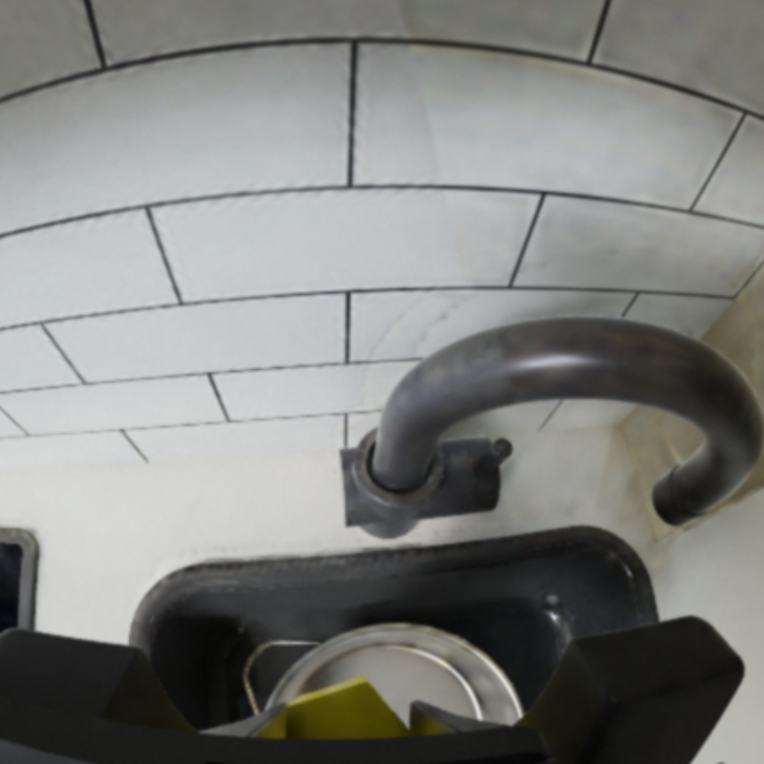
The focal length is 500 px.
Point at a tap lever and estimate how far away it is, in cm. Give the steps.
Position in the image: (487, 469)
Opposite edges: (486, 436), (493, 508)
Size in the image = √((493 − 486)² + (508 − 436)²) = 72 px
Real size ≈ 2.9 cm
Distance from the camera = focal length × real size ÷ size in the image = 500 × 2.9 ÷ 72 = 20.1 cm
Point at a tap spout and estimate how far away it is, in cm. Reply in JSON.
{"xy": [695, 371], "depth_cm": 9.7}
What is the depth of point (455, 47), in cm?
7.9
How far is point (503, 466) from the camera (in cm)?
23.9
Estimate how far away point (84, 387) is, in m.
0.170
